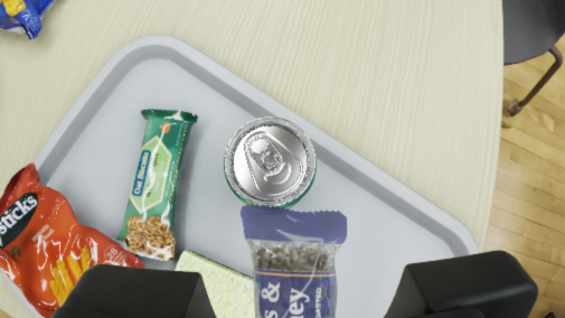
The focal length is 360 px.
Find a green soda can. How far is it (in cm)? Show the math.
Location: (289, 161)
Edges: (225, 156), (316, 167)
Size in the image = sqrt((316 - 225)^2 + (167 - 156)^2) = 92 px
Physical size ≈ 5.5 cm
Depth = focal length * physical size / size in the image = 360 * 5.5 / 92 = 21.5 cm
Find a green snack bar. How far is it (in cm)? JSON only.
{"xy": [139, 226], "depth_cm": 27.5}
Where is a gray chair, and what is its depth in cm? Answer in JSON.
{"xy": [539, 16], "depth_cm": 72.9}
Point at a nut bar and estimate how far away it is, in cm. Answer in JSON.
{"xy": [298, 251], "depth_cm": 14.5}
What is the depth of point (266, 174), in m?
0.211
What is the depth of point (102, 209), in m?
0.299
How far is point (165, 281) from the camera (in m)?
0.047
